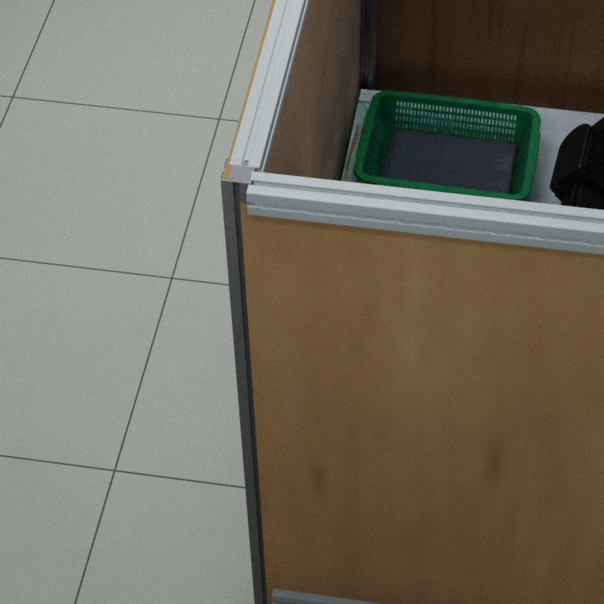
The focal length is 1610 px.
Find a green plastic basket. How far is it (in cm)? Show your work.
Position in the image: (367, 167)
Edge pixels: (360, 135), (538, 154)
Span in pixels = √((538 − 360)² + (154 − 135)²) = 179 px
Physical span ≈ 35.6 cm
Distance from the camera = focal length × physical span / span in pixels = 1610 × 35.6 / 179 = 320.2 cm
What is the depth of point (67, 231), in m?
4.238
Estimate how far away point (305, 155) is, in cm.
272.7
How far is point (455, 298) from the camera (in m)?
2.097
